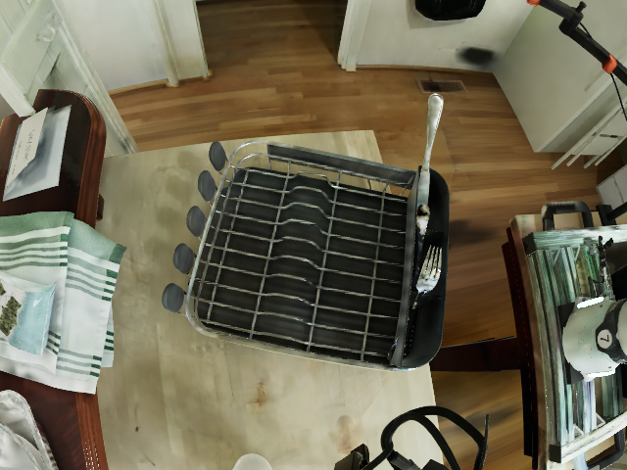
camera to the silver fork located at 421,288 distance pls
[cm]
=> ~44.9cm
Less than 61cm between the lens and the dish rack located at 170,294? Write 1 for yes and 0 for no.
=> 1
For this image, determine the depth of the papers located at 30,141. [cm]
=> ~46.9cm
